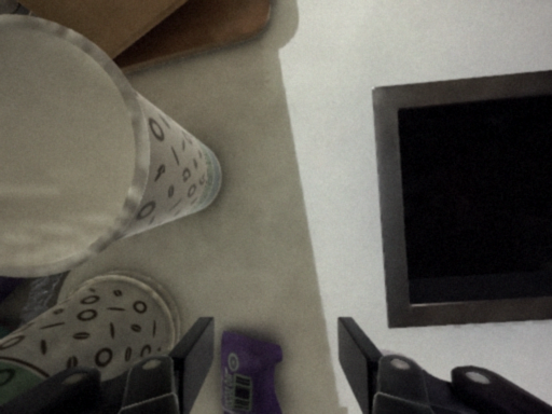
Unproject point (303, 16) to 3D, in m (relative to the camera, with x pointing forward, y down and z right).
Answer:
(0.172, -0.141, 0.020)

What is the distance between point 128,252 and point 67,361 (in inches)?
3.32

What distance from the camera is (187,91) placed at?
17.6 centimetres

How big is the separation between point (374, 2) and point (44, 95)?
21.1cm

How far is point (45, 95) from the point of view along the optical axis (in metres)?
0.090

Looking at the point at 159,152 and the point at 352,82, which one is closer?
the point at 159,152

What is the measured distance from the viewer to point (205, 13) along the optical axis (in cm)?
16.5

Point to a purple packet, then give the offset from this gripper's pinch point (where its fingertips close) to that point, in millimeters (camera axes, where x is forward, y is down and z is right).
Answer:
(249,377), offset (48, 58, -19)

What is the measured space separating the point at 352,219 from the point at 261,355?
0.123m

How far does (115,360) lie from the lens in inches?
4.97

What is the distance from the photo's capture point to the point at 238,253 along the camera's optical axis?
182 millimetres

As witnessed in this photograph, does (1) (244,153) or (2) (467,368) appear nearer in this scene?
(2) (467,368)

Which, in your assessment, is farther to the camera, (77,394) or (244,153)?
(244,153)

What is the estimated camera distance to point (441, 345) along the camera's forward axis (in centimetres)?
18.5

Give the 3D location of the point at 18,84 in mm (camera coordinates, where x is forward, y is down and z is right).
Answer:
(81, -43, -90)

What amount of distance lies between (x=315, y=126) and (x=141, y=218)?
5.46 inches

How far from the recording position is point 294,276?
0.183 metres

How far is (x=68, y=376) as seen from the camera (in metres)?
0.065
